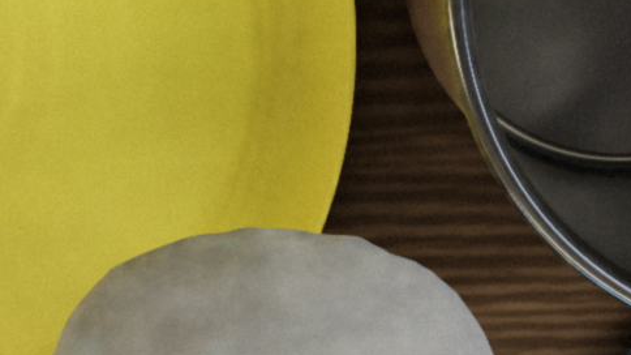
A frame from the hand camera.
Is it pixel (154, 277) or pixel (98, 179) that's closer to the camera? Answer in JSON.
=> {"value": "pixel (154, 277)"}
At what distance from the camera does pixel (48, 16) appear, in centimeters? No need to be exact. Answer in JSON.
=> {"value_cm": 16}
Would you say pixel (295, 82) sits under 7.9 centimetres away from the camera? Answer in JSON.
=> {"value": false}
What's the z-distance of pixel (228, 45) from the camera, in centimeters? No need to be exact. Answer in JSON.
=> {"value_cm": 16}
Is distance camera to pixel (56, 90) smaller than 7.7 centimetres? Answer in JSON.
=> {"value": false}
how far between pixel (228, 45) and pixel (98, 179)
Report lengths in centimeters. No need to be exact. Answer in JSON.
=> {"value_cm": 4}
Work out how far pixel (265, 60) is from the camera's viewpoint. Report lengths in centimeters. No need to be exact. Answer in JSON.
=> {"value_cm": 16}
